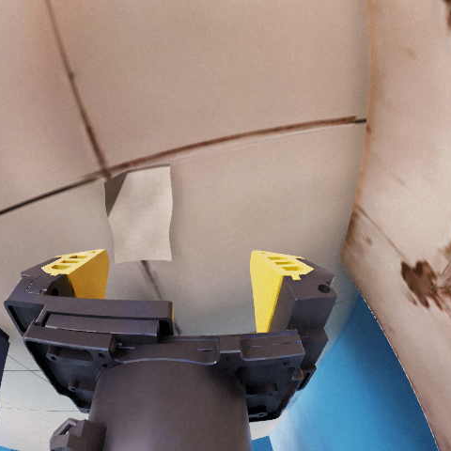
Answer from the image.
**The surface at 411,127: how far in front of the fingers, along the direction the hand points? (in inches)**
Looking down the gripper's axis, the fingertips are behind the surface at 411,127 by 0.3 in.

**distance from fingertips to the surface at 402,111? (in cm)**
The surface at 402,111 sits 20.3 cm from the gripper's fingertips.

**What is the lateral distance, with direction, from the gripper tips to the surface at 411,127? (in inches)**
The left/right gap between the gripper fingers and the surface at 411,127 measures 6.7 in to the right.

